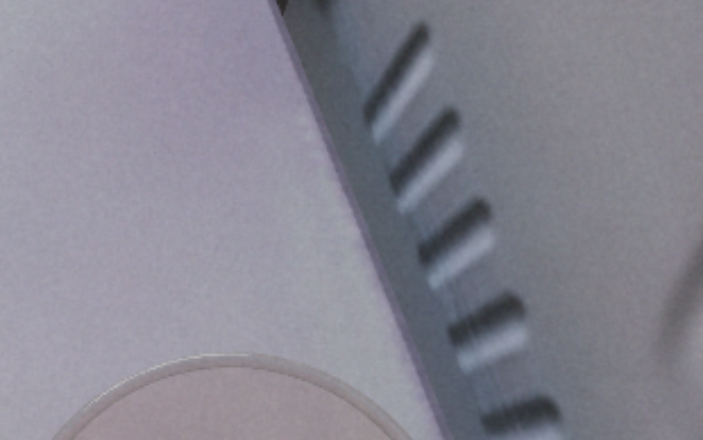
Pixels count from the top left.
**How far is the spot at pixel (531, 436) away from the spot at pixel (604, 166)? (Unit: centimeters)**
6.5

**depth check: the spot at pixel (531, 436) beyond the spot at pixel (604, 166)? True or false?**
true

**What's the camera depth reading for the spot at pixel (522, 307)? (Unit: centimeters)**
18.1

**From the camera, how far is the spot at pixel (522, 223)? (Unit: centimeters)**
17.5

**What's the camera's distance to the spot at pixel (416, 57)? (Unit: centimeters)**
20.4

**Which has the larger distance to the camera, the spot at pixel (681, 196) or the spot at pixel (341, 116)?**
spot at pixel (341, 116)

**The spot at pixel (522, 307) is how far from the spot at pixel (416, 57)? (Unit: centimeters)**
6.3

